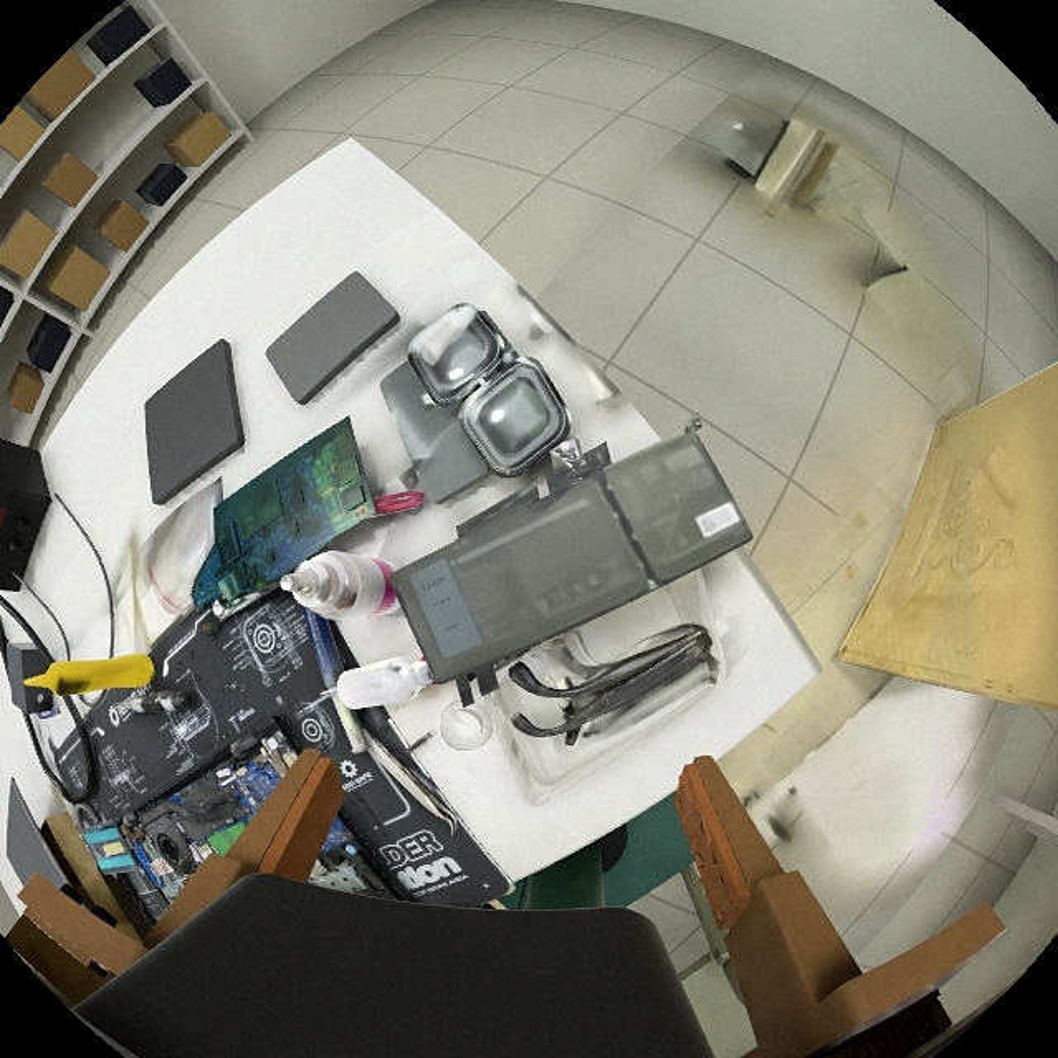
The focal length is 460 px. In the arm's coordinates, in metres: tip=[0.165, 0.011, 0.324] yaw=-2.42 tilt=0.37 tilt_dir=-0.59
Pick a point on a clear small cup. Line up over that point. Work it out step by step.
Clear small cup: pixel (471, 731)
Where the gripper would land: (555, 650)
Error right in the image ≈ -0.059 m
Error up in the image ≈ -0.061 m
Image right, in the arm's axes = (cos(yaw), sin(yaw)) = (cos(-2.42), sin(-2.42)) = (-0.751, -0.661)
Image up, in the arm's axes = (-sin(yaw), cos(yaw)) = (0.661, -0.751)
Move = error right · image right + error up · image up = -0.059 · (-0.751, -0.661) + (-0.061) · (0.661, -0.751) = (0.004, 0.085) m
Target = tip + move = (0.165, 0.011) + (0.004, 0.085) = (0.169, 0.096) m
Distance to move = √(0.004² + 0.085²) = 0.085 m
Lined up before the move (within 0.02 m)? 0.085 ≥ 0.02, so no
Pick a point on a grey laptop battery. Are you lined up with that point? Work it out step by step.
Grey laptop battery: pixel (642, 513)
Where the gripper would land: (555, 650)
Error right in the image ≈ 0.053 m
Error up in the image ≈ 0.085 m
Image right, in the arm's axes = (cos(yaw), sin(yaw)) = (cos(-2.42), sin(-2.42)) = (-0.751, -0.661)
Image up, in the arm's axes = (-sin(yaw), cos(yaw)) = (0.661, -0.751)
Move = error right · image right + error up · image up = 0.053 · (-0.751, -0.661) + 0.085 · (0.661, -0.751) = (0.016, -0.099) m
Target = tip + move = (0.165, 0.011) + (0.016, -0.099) = (0.181, -0.088) m
Distance to move = √(0.016² + (-0.099)²) = 0.100 m
Lined up (within 0.02 m)? 0.100 ≥ 0.02, so no
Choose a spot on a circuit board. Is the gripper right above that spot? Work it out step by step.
Circuit board: pixel (323, 481)
Where the gripper would land: (555, 650)
Error right in the image ≈ -0.166 m
Error up in the image ≈ 0.117 m
Image right, in the arm's axes = (cos(yaw), sin(yaw)) = (cos(-2.42), sin(-2.42)) = (-0.751, -0.661)
Image up, in the arm's axes = (-sin(yaw), cos(yaw)) = (0.661, -0.751)
Move = error right · image right + error up · image up = -0.166 · (-0.751, -0.661) + 0.117 · (0.661, -0.751) = (0.202, 0.022) m
Target = tip + move = (0.165, 0.011) + (0.202, 0.022) = (0.367, 0.033) m
Distance to move = √(0.202² + 0.022²) = 0.203 m
Lined up (within 0.02 m)? 0.203 ≥ 0.02, so no
